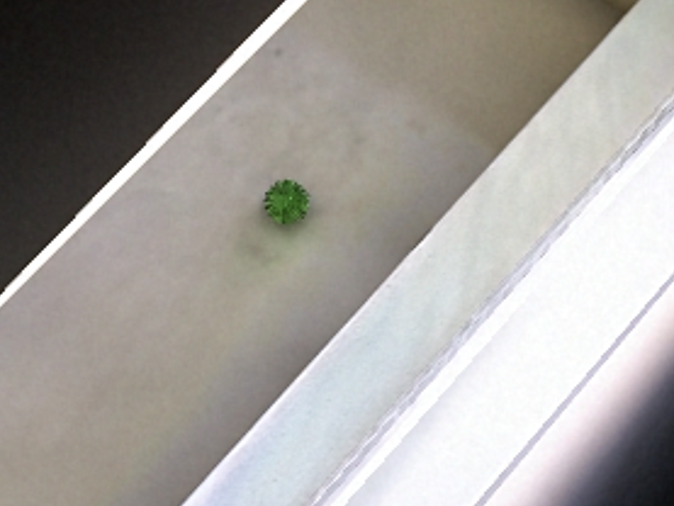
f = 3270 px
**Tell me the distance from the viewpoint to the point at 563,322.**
About 2.5 m

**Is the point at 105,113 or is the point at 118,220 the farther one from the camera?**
The point at 118,220

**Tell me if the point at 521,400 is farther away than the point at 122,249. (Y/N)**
N

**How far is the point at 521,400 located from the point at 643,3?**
About 0.4 m

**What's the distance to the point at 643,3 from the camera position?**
About 2.6 m

